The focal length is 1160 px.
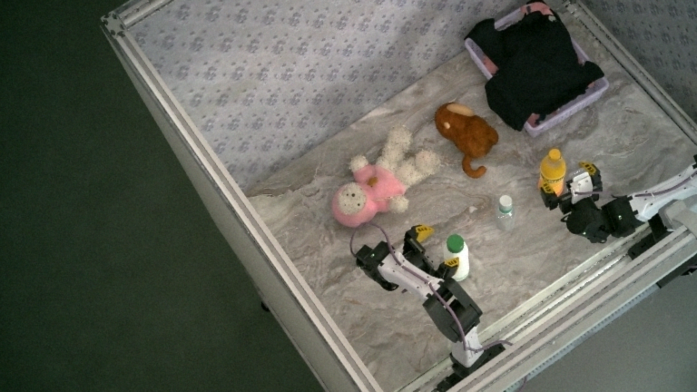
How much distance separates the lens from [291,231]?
316.1 centimetres

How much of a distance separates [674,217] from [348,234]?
4.102ft

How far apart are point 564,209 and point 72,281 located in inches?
75.27

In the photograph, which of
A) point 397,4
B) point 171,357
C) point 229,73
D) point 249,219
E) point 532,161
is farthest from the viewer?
point 171,357

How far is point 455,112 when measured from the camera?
3.153m

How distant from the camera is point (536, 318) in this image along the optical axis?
118.14 inches

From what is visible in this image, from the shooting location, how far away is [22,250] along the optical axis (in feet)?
13.428

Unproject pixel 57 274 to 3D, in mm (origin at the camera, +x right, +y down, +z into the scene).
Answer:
(-1010, 273, 4042)

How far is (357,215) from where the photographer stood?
3064 mm

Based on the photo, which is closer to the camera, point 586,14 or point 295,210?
point 295,210

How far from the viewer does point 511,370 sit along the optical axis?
1.953m

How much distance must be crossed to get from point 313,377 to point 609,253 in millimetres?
1175

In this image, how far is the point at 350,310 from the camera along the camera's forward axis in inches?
120.20

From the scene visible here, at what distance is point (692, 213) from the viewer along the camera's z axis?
2.007 meters

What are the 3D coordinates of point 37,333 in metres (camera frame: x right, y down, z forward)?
(-1.058, 0.468, 3.963)

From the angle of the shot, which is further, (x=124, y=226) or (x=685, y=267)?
(x=124, y=226)

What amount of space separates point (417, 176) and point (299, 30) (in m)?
0.561
